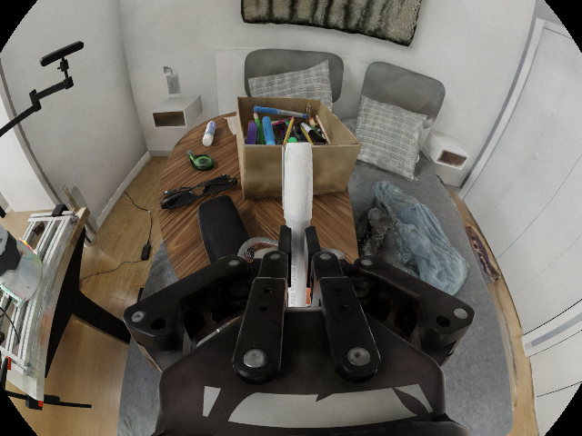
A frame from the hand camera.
Say the move that gets the fingers lined up with the green correction tape dispenser.
A) left 17.5 cm, then up 1.3 cm
B) right 17.5 cm, then up 1.3 cm
Answer: A
What's the approach distance from the fingertips to the green correction tape dispenser?
A) 3.2 cm
B) 6.8 cm
C) 30.3 cm
D) 14.4 cm
Answer: C
